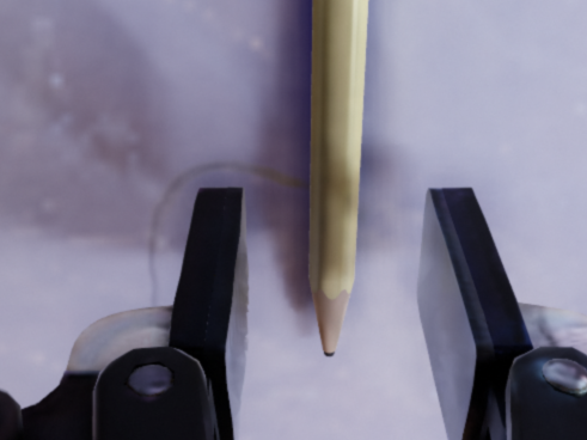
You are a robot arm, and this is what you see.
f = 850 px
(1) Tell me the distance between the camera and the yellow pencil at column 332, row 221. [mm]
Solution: 132 millimeters
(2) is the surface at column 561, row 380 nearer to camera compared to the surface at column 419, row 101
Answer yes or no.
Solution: yes
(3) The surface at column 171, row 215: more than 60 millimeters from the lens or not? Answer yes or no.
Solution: yes
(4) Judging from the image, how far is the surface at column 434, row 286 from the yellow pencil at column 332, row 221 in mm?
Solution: 20 millimeters
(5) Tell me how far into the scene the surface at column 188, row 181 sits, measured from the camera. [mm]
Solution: 136 millimeters
